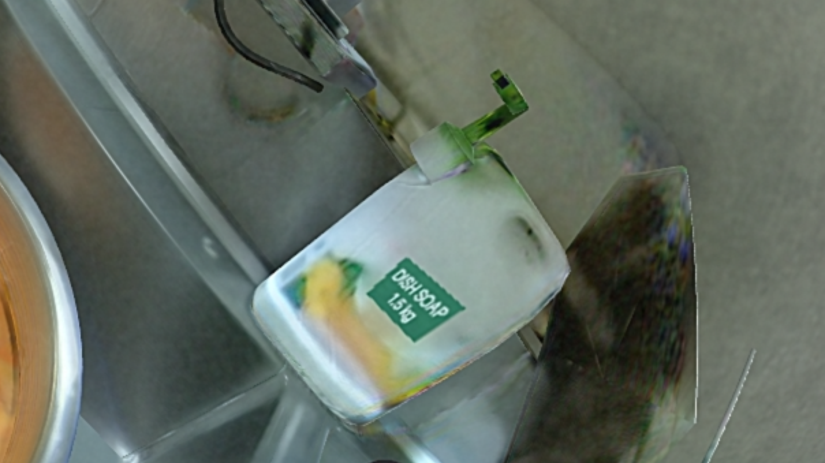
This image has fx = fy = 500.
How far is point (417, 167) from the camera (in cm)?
35.4
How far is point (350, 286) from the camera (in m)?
0.37
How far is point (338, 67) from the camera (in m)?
0.35
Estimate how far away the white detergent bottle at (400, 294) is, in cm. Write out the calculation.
Real size ≈ 22.7 cm
Edges: (297, 372), (529, 198)
Size in pixels = √((529 - 297)² + (372 - 198)²) = 290 px
Depth = focal length · real size / size in pixels = 500 · 22.7 / 290 = 39.1 cm
